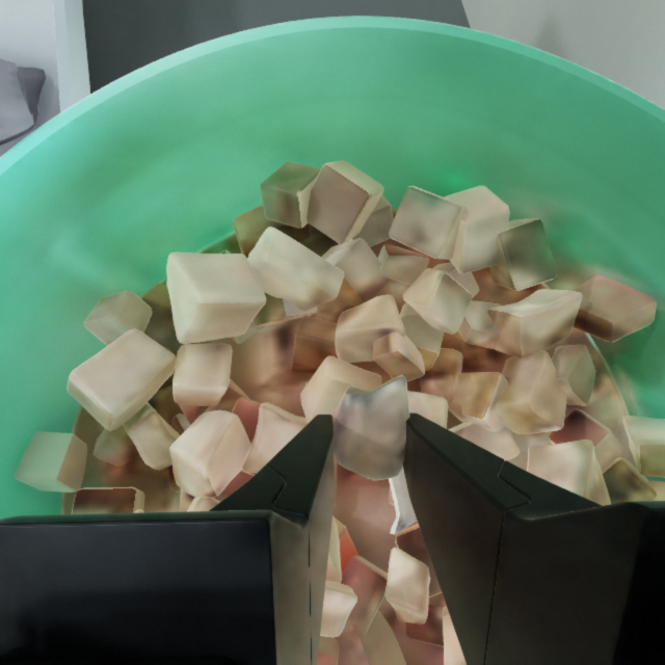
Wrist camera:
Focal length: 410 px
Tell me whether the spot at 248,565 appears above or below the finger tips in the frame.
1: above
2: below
2

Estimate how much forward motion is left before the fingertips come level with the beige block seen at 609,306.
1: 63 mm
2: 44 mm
1

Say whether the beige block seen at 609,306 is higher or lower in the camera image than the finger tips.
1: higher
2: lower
1

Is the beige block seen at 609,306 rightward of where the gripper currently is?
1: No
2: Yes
2

